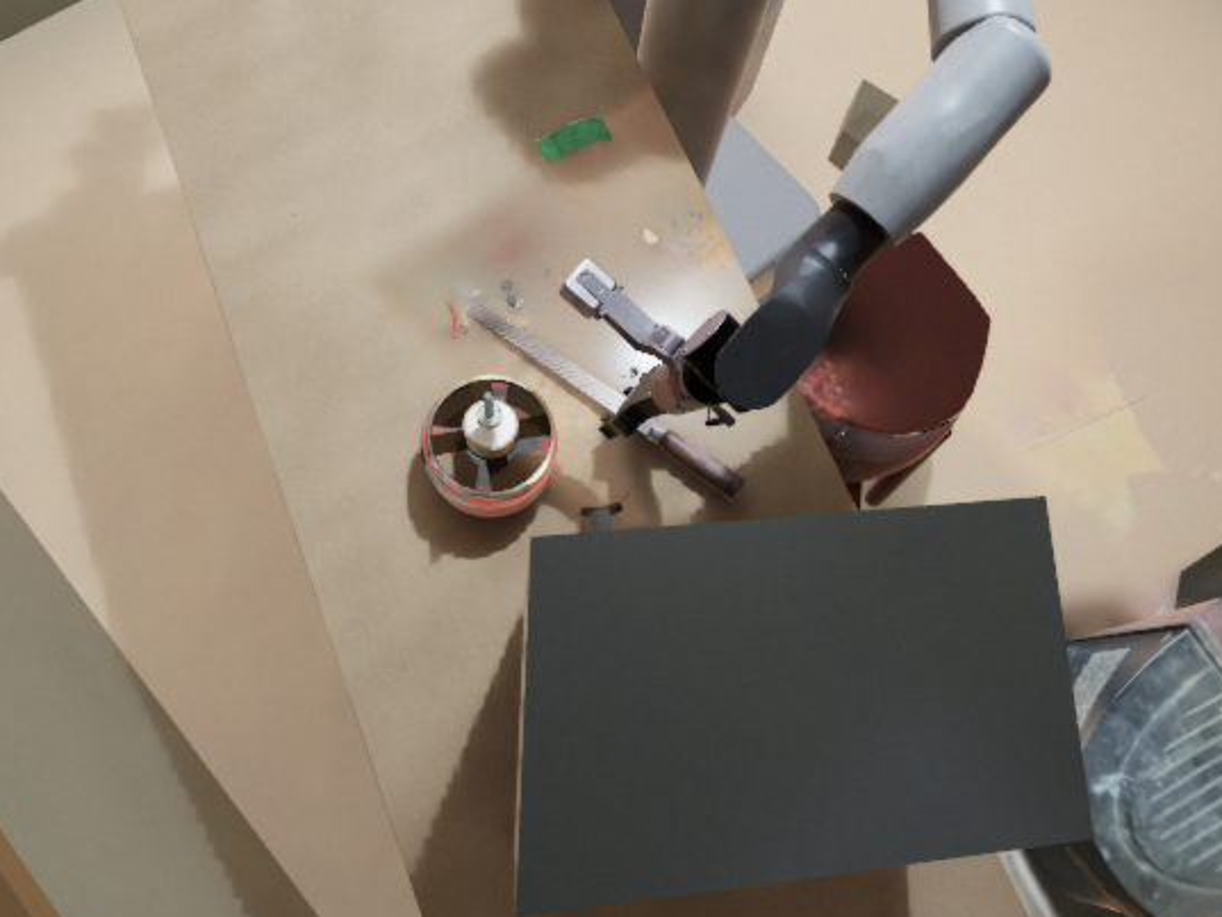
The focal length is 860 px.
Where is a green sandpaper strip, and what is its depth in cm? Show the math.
Pixel: (549, 151)
Endpoints: (539, 150), (605, 125)
Size in pixels = sqrt((605 - 539)^2 + (150 - 125)^2) = 71 px
Physical size ≈ 9.5 cm
Distance from the camera = focal length * physical size / size in pixels = 860 * 9.5 / 71 = 115.1 cm
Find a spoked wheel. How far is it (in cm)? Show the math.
Pixel: (488, 431)
Endpoints: (490, 376), (490, 500)
Size in pixels = 500 - 376 = 124 px
Physical size ≈ 13.9 cm
Distance from the camera = focal length * physical size / size in pixels = 860 * 13.9 / 124 = 96.4 cm
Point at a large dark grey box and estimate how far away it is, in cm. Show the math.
Pixel: (697, 758)
Endpoints: (518, 728), (1066, 653)
Size in pixels = sqrt((1066 - 518)^2 + (728 - 653)^2) = 553 px
Physical size ≈ 41.0 cm
Distance from the camera = focal length * physical size / size in pixels = 860 * 41.0 / 553 = 63.8 cm
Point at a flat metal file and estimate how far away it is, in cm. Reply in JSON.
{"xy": [572, 376], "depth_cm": 102.6}
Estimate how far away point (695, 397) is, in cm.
81.2
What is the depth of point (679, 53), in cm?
122.8
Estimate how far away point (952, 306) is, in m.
1.49
